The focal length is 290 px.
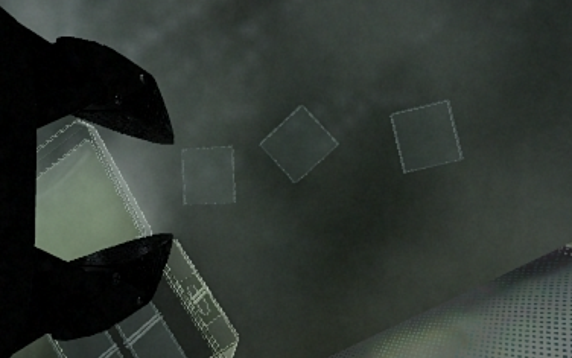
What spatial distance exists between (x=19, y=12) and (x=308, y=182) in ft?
1.06

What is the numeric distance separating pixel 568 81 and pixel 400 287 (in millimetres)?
212

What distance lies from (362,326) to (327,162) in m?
0.14

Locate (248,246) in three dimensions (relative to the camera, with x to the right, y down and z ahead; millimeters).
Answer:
(-34, 62, 251)

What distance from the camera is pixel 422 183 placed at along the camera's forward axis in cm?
24.4

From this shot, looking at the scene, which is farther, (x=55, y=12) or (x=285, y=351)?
(x=55, y=12)

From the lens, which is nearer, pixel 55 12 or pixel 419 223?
pixel 419 223

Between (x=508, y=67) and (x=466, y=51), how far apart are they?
3.6 cm

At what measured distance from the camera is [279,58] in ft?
0.84

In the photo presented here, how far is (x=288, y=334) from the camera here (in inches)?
9.69

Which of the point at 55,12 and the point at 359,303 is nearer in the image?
the point at 359,303

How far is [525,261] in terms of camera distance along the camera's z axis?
0.777 ft

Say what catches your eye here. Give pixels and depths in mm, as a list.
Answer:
- clear short divider (213, 171): 254 mm

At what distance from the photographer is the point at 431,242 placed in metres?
0.24

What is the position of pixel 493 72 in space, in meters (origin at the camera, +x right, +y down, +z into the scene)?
(0.169, -0.085, 0.244)

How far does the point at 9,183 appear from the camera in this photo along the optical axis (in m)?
0.06

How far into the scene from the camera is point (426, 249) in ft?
0.79

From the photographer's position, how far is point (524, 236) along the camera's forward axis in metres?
0.24
